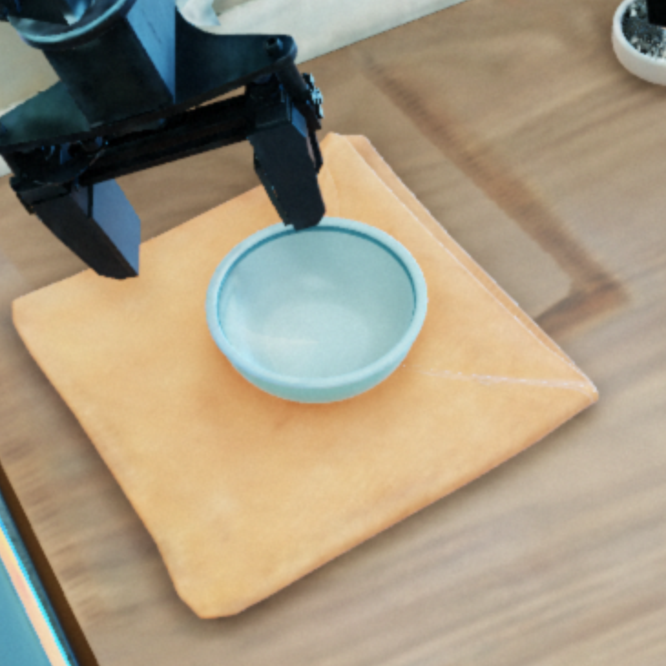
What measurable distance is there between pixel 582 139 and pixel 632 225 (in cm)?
4.4

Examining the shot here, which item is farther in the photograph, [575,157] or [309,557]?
[575,157]

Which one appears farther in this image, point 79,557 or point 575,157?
point 575,157

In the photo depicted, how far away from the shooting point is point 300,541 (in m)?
0.664

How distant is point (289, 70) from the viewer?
62.0 centimetres

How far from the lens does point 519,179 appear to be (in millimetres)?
768

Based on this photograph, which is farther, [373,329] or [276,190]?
[373,329]

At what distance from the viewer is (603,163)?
0.771 metres

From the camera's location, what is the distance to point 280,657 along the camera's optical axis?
64.9 centimetres

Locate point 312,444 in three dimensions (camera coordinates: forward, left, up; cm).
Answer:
(68.9, 0.6, -3.5)

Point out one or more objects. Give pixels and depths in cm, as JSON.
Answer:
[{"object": "grey green bowl", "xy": [263, 305], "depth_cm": 72.1}]

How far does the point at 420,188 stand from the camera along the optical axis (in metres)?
0.767

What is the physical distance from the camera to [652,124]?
2.565 feet

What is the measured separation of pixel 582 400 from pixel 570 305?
47 mm

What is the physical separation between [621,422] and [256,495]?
0.396 feet

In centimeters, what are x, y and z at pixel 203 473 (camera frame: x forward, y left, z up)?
(68.4, 4.1, -4.4)

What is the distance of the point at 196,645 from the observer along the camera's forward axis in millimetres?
653

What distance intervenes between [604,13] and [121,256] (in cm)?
25.1
